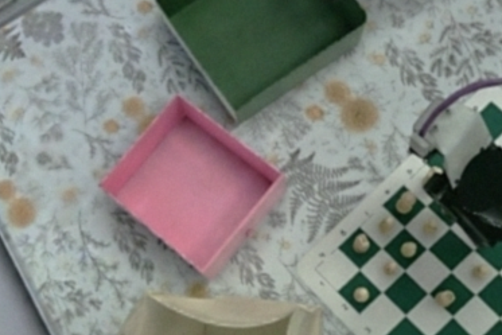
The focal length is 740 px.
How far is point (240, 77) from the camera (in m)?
0.96
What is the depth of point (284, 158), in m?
0.93
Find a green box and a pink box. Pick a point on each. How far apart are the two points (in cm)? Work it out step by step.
Green box: at (284, 31), depth ≈ 96.4 cm
Pink box: at (156, 183), depth ≈ 94.7 cm
Offset in the image plane ≈ 25.9 cm
Depth offset = 96.4 - 94.7 = 1.7 cm
Distance = √(offset in the image plane² + depth offset²) = √(25.9² + 1.7²) = 26.0 cm
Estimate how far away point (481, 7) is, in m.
0.93
